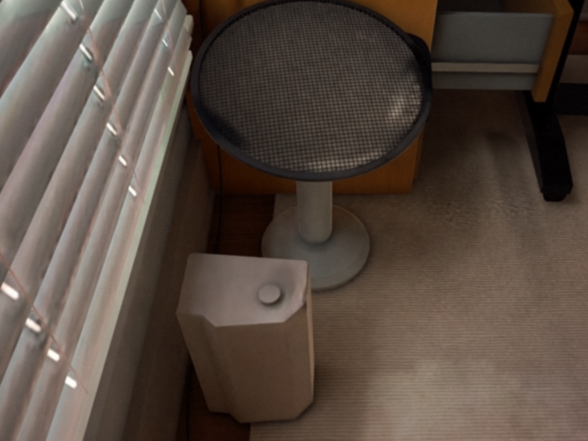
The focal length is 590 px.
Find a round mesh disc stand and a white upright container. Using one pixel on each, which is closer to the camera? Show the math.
Round mesh disc stand: pixel (309, 127), depth ≈ 98.6 cm
White upright container: pixel (268, 309), depth ≈ 79.4 cm
Compare the depths: 79.4 < 98.6
Closer: white upright container
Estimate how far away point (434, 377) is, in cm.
106.3
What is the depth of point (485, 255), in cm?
126.4
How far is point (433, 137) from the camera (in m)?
1.533
